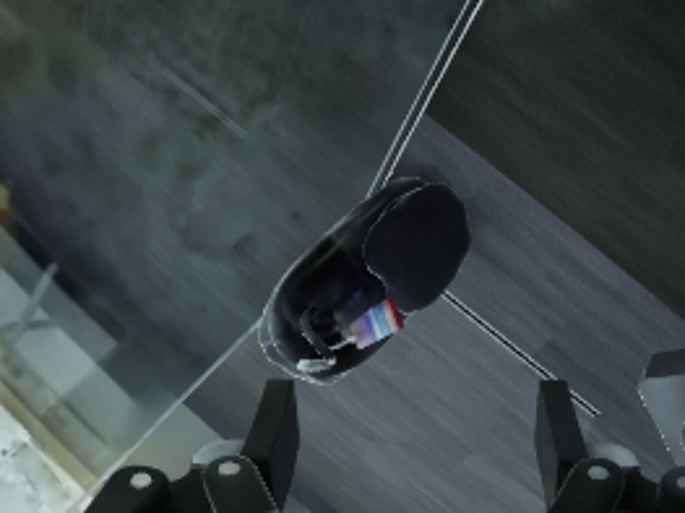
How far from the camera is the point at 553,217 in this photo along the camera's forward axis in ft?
5.117

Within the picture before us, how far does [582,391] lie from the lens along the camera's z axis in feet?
6.031

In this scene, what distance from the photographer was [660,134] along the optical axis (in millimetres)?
1279

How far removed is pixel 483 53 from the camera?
4.660 ft

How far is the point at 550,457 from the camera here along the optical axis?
0.164 m

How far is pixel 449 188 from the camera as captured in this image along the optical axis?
1639 millimetres

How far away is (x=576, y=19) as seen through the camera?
4.096 ft

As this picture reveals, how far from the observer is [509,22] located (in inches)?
52.76

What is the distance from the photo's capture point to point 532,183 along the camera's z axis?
1540 mm
